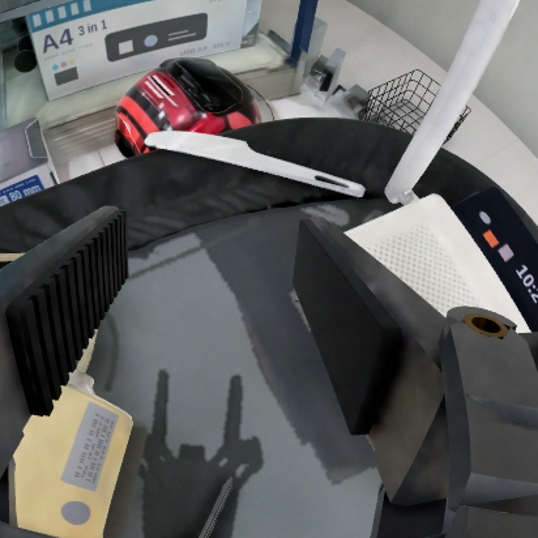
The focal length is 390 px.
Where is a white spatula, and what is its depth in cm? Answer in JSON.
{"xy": [213, 149], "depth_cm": 25.3}
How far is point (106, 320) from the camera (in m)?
0.20
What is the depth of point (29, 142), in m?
0.61
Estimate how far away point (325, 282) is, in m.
0.08
